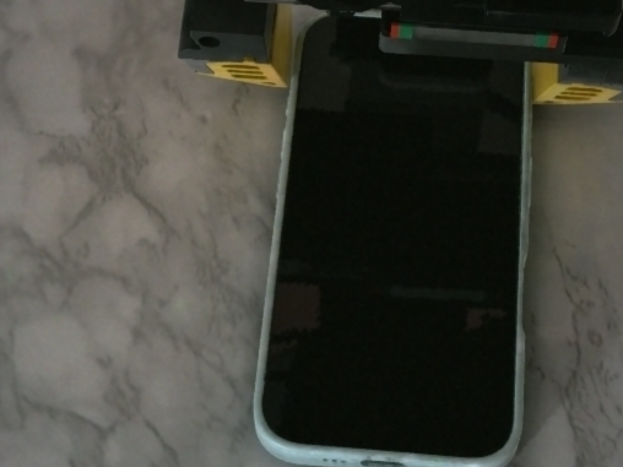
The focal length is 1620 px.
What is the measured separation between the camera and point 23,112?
0.51 meters

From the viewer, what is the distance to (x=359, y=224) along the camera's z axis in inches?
18.70

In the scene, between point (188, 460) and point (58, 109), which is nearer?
point (188, 460)

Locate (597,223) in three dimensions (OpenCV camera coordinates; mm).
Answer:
(87, -3, 488)

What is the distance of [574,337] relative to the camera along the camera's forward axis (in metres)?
0.47

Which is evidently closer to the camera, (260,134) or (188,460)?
(188,460)

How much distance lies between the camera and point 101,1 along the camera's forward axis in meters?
0.53

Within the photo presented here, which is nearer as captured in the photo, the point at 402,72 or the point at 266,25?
the point at 266,25

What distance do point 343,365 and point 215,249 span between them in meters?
0.06

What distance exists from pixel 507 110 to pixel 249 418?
0.407 ft

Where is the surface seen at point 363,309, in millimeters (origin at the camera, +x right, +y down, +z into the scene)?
(15, 22, 462)

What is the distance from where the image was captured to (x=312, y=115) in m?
0.49

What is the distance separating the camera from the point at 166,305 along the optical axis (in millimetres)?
475

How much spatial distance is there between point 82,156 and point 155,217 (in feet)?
0.11

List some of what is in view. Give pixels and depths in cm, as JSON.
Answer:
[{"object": "light blue phone case", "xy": [496, 463], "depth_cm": 44.0}, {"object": "black phone", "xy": [386, 374], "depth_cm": 45.2}]

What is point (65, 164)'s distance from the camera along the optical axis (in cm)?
49.9

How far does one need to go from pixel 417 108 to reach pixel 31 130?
0.396 ft

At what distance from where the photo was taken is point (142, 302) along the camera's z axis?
1.560ft
